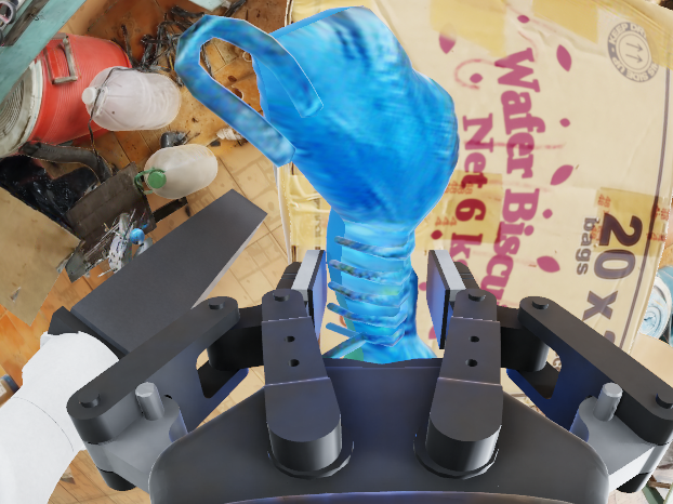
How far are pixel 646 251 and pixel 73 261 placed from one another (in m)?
1.271

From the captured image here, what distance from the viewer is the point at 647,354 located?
279 mm

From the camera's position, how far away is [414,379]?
0.083m

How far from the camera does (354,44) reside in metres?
0.120

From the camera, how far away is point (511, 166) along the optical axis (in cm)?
22.8

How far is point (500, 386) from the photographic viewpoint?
0.220ft

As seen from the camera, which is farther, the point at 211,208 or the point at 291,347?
the point at 211,208

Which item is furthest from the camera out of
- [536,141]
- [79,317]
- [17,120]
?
[17,120]

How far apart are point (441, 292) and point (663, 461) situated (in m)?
1.625

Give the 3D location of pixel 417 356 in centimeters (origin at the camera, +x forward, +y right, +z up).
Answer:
(15.1, 3.1, -4.0)

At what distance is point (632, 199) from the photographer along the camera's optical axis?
0.747 feet

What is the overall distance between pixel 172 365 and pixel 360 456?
0.165ft

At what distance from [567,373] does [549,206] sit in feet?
0.573

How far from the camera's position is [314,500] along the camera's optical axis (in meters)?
0.031

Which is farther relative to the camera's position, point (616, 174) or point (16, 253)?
point (16, 253)

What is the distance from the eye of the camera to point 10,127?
758mm

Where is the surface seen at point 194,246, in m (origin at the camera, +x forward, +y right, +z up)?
(0.857, -0.308, 0.012)
